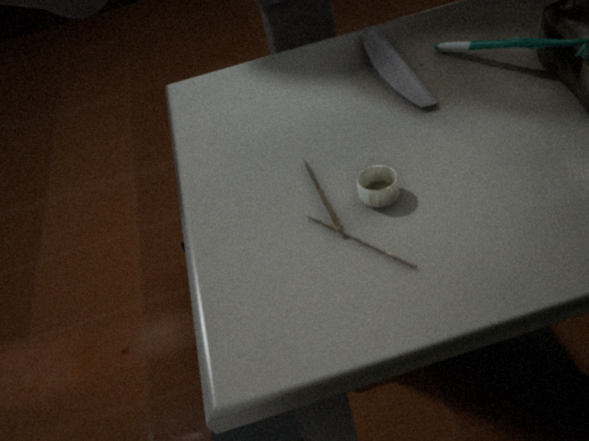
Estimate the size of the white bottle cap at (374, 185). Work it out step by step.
Real size ~ 3.1 cm
Endpoints: (357, 187), (398, 184)
Size in the image = sqrt((398 - 357)**2 + (187 - 184)**2) = 41 px
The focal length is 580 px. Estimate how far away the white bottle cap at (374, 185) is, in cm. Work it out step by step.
Depth = focal length * real size / size in the image = 580 * 3.1 / 41 = 43.9 cm
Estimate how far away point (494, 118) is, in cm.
49.5
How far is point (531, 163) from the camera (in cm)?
44.5
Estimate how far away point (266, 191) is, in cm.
48.3
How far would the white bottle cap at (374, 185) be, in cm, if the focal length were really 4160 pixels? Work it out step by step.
Depth = focal length * real size / size in the image = 4160 * 3.1 / 41 = 314.5 cm
